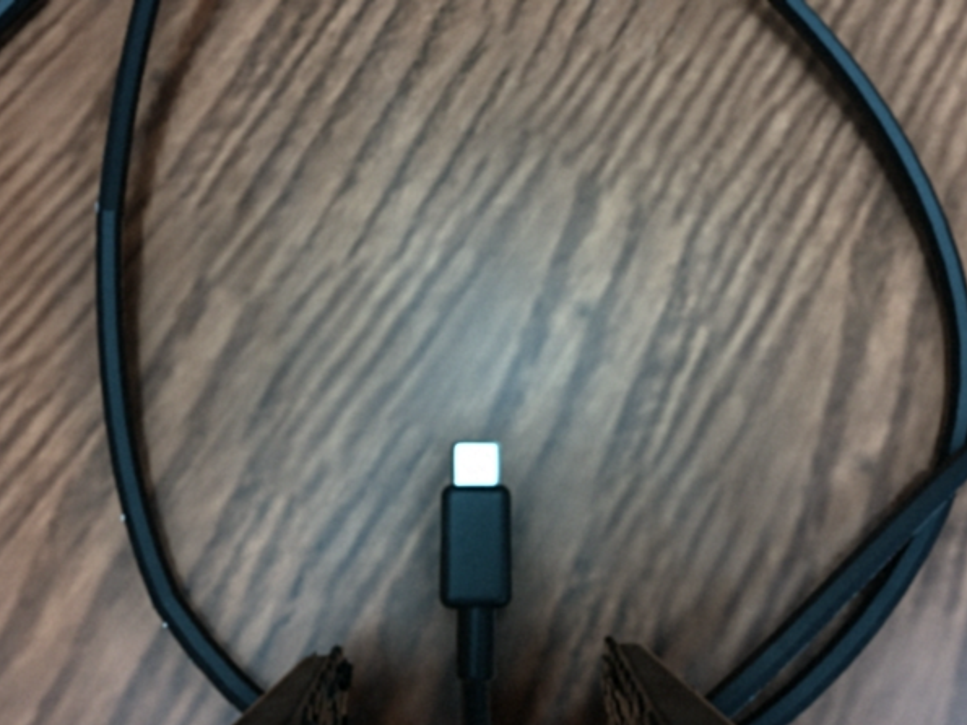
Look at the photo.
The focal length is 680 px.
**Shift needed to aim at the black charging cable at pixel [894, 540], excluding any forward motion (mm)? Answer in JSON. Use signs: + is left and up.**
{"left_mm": -63, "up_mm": 11}

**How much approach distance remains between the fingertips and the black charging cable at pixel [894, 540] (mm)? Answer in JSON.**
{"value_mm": 17}

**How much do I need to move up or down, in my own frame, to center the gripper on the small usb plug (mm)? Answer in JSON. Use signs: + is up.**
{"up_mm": 10}

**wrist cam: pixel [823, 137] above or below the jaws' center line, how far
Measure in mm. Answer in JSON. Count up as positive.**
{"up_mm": 66}

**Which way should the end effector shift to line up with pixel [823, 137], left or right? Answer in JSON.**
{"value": "right"}

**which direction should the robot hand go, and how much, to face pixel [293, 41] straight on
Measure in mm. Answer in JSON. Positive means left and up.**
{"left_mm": 35, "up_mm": 84}

